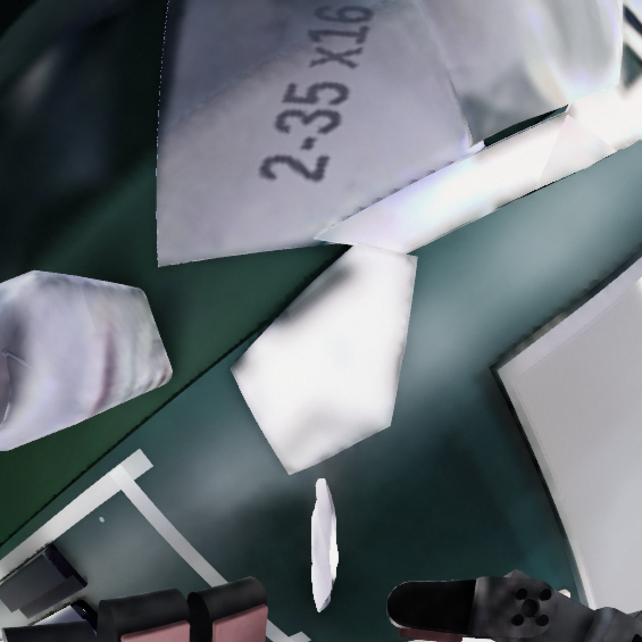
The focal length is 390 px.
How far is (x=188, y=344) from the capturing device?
0.588 ft

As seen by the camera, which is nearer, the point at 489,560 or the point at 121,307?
the point at 121,307

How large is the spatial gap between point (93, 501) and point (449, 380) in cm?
19.2

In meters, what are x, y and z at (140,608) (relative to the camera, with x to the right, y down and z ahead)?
(-0.052, 0.083, 0.083)

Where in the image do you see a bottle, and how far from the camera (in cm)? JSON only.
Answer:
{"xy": [71, 343], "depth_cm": 10.0}

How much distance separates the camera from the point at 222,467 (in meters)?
0.17

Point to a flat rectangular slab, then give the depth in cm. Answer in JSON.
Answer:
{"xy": [634, 525], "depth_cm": 15.2}

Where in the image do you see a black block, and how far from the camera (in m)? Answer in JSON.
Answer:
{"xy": [35, 576], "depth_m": 0.153}

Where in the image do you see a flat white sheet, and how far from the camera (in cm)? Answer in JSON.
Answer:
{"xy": [328, 348], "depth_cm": 16.1}

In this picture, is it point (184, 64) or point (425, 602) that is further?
point (184, 64)

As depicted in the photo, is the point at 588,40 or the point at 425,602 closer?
the point at 425,602

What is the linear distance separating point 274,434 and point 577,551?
0.609 feet

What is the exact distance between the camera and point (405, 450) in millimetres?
171

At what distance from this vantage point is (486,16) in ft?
0.46

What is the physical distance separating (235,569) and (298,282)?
14.9 cm

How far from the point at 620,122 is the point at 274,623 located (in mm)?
364

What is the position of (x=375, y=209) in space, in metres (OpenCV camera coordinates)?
(0.025, -0.050, 0.169)

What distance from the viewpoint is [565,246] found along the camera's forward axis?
0.571ft

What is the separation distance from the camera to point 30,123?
7.01 inches

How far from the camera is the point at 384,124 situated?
18.1 cm

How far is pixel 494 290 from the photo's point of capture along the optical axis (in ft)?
0.57
